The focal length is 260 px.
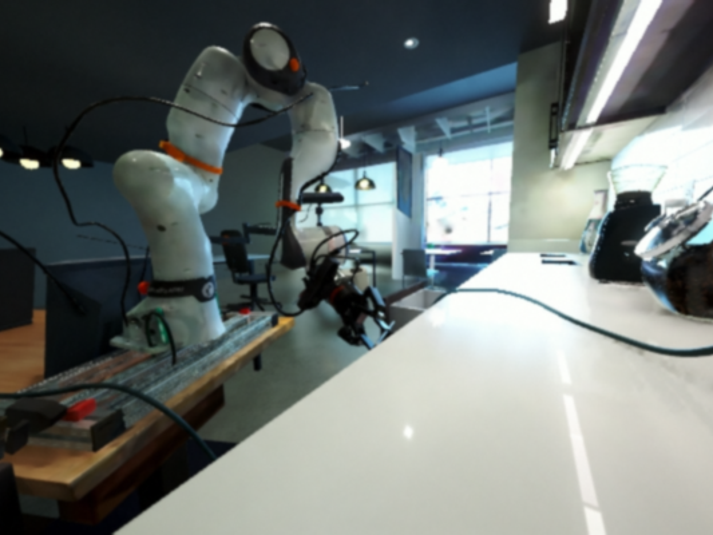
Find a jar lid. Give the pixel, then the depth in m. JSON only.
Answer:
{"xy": [676, 234], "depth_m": 0.419}

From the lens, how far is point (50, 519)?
919mm

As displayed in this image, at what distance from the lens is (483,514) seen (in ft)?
0.46

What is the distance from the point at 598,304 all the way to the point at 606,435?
0.48 metres

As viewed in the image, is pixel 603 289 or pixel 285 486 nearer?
pixel 285 486

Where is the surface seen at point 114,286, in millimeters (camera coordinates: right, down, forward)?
(-515, 41, 600)

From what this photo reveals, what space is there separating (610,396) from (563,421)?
0.246ft

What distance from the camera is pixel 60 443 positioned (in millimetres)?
387

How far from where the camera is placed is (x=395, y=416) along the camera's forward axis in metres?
0.22

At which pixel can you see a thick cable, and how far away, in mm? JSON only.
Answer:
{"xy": [169, 412], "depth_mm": 436}

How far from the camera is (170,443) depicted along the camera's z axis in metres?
0.47

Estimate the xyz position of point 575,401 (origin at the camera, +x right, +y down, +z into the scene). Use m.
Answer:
(0.202, 0.122, 0.227)

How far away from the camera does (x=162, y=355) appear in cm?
58.5

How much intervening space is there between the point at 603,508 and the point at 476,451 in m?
0.07

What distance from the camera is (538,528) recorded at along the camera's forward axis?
0.13 metres

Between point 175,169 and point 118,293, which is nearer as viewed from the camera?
point 175,169

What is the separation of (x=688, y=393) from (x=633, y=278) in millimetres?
742

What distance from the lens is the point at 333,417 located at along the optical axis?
22.4 centimetres
